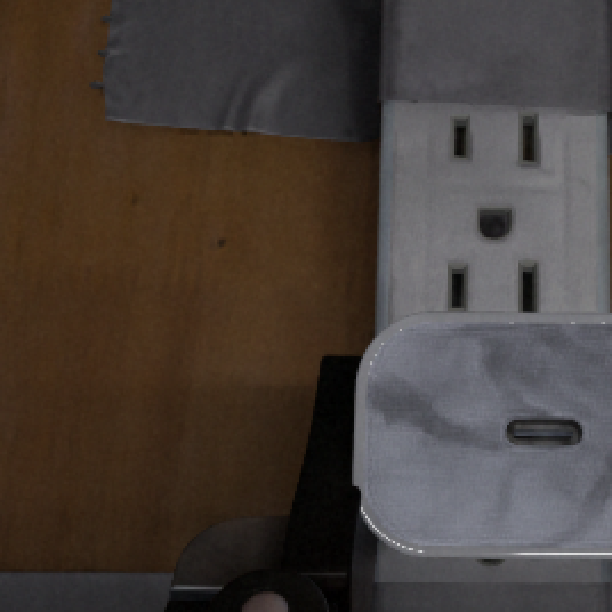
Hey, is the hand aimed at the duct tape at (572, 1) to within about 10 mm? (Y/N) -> N
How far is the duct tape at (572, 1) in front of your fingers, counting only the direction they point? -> about 92 mm
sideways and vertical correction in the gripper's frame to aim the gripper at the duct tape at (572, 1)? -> 11 mm right, 22 mm up
